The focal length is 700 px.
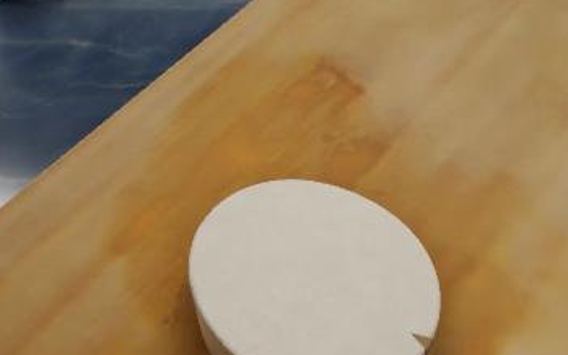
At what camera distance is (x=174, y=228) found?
0.666 feet

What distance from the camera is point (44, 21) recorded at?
278 mm

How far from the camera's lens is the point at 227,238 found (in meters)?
0.178

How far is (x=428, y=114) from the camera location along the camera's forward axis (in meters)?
0.226

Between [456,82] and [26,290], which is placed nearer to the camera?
[26,290]

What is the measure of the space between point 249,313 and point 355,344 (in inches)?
1.03

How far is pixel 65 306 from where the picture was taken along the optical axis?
18.9cm

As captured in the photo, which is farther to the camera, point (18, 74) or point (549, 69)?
point (18, 74)

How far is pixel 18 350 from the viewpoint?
182 mm

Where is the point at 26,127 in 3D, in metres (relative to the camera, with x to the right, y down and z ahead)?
(-0.090, -0.017, 0.248)

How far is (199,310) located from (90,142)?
8.0cm

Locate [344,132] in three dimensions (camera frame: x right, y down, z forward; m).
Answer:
(0.019, -0.014, 0.223)

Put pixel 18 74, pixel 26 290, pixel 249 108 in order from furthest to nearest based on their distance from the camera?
1. pixel 18 74
2. pixel 249 108
3. pixel 26 290

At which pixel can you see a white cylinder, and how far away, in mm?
(339,306), 167 mm

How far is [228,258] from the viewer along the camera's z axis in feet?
0.573

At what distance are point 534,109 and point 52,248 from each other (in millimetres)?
156

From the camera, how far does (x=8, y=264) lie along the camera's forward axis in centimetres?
19.7

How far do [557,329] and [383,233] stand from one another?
0.055 m
